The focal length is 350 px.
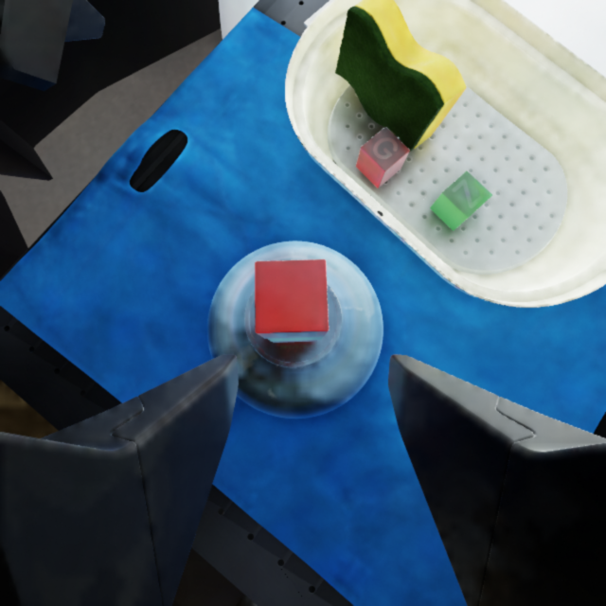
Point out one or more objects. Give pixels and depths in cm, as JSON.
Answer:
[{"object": "green cube", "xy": [463, 205], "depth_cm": 28.3}, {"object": "red cube", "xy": [296, 304], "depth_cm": 14.1}]

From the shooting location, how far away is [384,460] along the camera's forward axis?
28.3 cm

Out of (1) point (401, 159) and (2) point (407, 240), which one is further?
(1) point (401, 159)

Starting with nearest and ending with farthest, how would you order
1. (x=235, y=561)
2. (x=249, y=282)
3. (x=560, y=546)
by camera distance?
(x=560, y=546) → (x=249, y=282) → (x=235, y=561)

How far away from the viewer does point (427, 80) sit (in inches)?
10.03

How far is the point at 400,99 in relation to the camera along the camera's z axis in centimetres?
28.3

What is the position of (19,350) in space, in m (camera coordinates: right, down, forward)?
(-0.242, 0.041, 0.300)

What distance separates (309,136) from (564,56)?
22.1 cm

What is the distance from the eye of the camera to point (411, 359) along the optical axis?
9.4 cm

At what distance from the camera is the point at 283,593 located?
0.268m

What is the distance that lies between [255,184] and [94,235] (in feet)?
0.500

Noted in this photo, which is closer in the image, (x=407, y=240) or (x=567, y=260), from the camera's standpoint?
(x=407, y=240)

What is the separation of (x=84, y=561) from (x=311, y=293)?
110 millimetres

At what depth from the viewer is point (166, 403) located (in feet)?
0.210

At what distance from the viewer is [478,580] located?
59 mm

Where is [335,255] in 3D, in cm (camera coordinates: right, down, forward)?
(2.4, -3.5, 26.1)

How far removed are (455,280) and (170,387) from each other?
0.790 feet

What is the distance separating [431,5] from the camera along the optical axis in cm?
31.3
